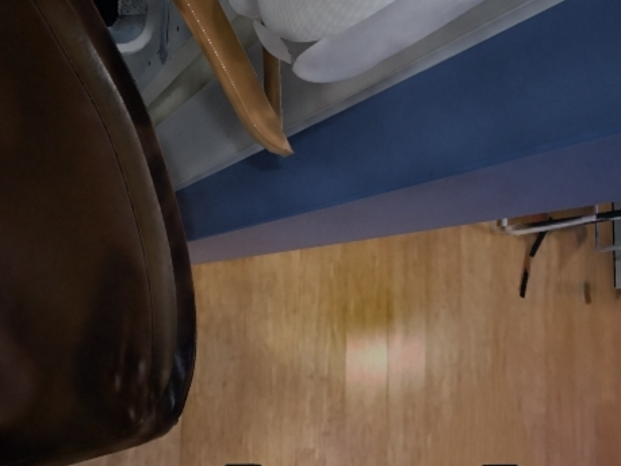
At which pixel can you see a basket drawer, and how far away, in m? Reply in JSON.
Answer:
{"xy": [133, 30], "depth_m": 0.621}

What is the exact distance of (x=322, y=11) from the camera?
0.199 meters

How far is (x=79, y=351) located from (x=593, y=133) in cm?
36.5

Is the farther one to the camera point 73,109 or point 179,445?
point 179,445

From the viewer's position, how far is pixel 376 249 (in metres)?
1.506

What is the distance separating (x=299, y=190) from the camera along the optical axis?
0.405 m

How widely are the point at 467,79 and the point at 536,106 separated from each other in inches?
1.82

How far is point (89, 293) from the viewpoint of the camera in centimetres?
41.2

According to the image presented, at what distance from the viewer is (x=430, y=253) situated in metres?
1.604

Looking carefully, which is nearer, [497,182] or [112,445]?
[497,182]

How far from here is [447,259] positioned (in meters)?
1.634

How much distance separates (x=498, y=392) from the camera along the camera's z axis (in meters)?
1.691

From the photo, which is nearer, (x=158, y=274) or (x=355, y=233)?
(x=158, y=274)

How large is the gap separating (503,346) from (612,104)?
164.1 cm

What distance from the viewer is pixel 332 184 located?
0.369 m

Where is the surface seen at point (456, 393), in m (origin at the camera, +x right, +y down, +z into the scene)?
(0.420, 0.460, 1.602)

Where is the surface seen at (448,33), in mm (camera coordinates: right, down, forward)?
(66, -95, 272)

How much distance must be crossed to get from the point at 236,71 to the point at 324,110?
0.200 feet
